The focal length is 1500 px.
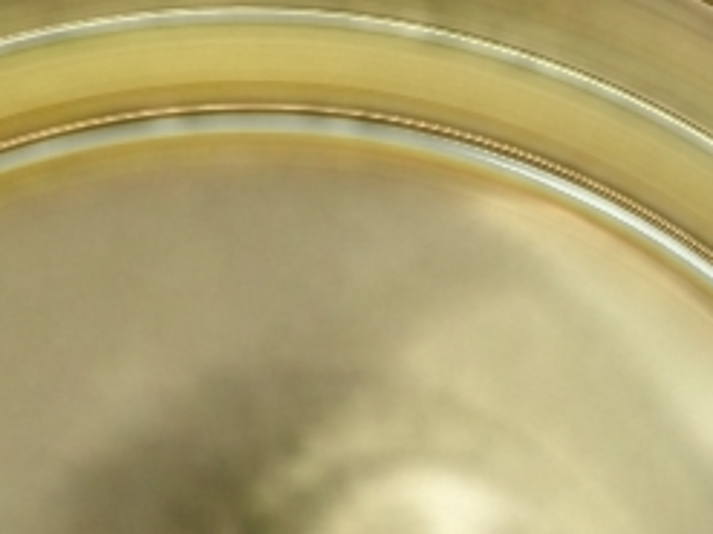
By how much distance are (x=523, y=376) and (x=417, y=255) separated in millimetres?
13

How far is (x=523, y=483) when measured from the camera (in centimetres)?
11.8

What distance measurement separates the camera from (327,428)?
0.115m

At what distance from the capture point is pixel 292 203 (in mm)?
119

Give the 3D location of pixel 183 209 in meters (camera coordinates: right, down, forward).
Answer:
(-0.014, -0.005, 0.118)

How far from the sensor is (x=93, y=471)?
0.113m

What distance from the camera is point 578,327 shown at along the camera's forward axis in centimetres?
12.1

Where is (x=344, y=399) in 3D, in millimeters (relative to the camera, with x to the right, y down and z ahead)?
(-1, 10, 116)

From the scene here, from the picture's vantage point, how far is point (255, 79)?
0.120 metres

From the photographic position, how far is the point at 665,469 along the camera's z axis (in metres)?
0.120

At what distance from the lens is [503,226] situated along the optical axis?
0.399ft

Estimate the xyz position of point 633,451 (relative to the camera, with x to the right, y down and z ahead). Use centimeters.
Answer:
(2.2, 1.5, 12.0)

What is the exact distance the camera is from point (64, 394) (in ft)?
0.374
